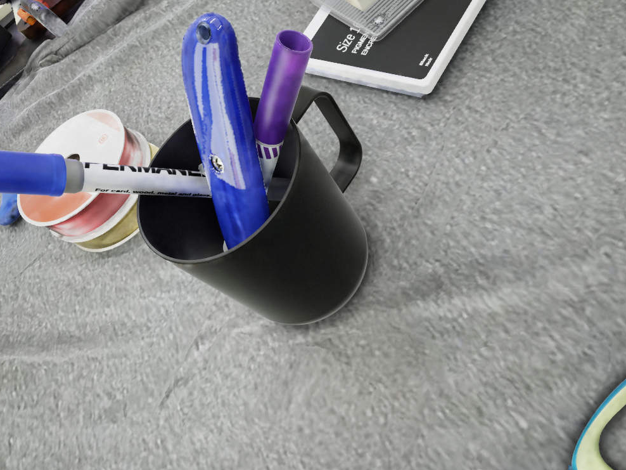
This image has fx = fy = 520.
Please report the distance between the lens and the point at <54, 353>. about 36.4 cm
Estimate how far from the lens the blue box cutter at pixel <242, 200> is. about 22.0 cm
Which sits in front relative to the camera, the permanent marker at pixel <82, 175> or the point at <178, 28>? the permanent marker at pixel <82, 175>
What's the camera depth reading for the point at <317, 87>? about 37.3 cm
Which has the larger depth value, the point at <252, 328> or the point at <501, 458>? the point at <252, 328>
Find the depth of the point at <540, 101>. about 29.2 cm
